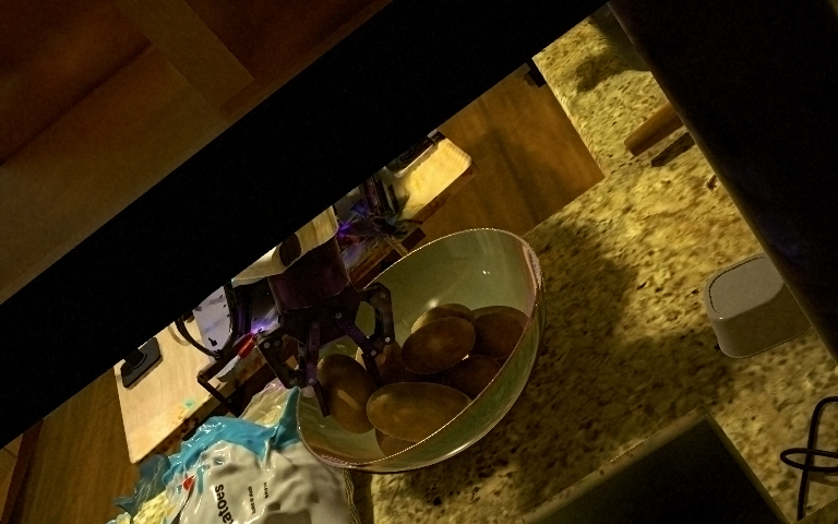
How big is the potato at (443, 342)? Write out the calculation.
Real span ≈ 8.1 cm
Edge pixels: (402, 363), (473, 327)
Span in the image = √((473 − 402)² + (363 − 327)²) = 80 px
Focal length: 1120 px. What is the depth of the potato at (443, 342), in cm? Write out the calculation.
Depth = focal length × real span ÷ span in the image = 1120 × 8.1 ÷ 80 = 113.4 cm
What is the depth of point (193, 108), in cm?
60.8
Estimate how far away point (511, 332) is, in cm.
109.3
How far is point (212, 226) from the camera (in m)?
0.509
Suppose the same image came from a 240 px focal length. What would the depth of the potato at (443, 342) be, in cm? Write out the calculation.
Depth = focal length × real span ÷ span in the image = 240 × 8.1 ÷ 80 = 24.3 cm
